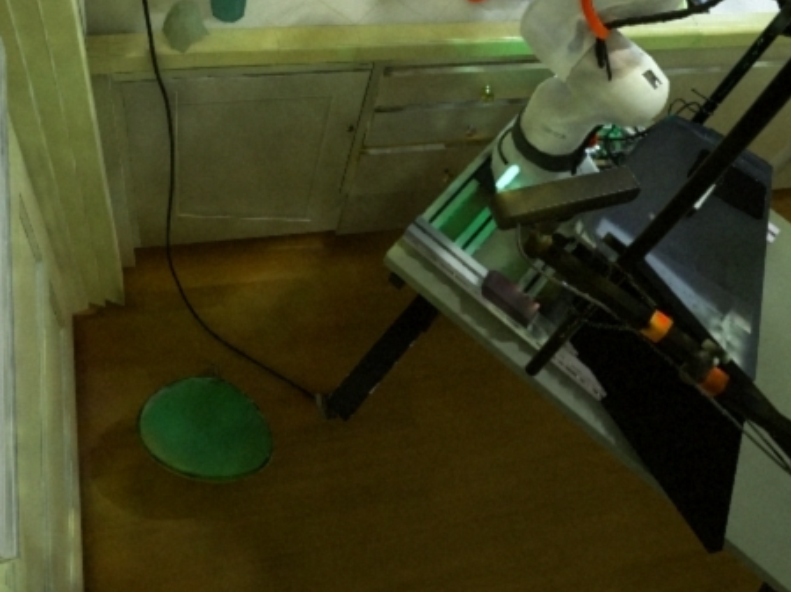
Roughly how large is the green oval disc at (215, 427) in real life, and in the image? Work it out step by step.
Physical span ~ 27.7 cm
Edges: (140, 427), (266, 427)
Apparent span = 266 - 140 = 126 px
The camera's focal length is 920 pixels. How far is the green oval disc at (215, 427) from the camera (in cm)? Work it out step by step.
Distance from the camera = focal length * physical span / apparent span = 920 * 27.7 / 126 = 202.3 cm
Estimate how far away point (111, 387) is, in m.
2.28
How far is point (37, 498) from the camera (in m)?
1.57
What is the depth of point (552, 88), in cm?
147.5
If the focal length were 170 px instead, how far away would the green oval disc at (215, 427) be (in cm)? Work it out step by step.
Distance from the camera = focal length * physical span / apparent span = 170 * 27.7 / 126 = 37.4 cm
